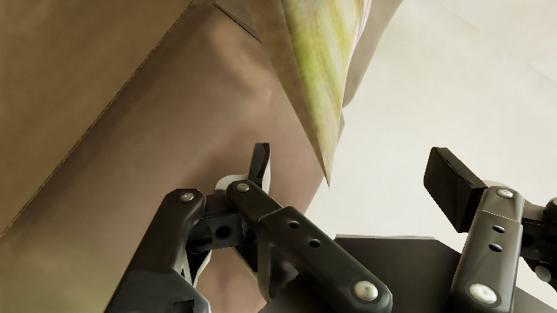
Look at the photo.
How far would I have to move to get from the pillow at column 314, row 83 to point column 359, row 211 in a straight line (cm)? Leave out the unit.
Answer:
95.5
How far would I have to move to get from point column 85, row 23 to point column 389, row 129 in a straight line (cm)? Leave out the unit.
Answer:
110.6
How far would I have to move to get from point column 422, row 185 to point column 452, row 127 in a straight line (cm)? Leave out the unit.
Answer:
31.5
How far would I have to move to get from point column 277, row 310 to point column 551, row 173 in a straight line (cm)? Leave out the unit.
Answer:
181.9
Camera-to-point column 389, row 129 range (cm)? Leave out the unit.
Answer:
122.8
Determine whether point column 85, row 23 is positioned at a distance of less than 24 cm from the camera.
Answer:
No
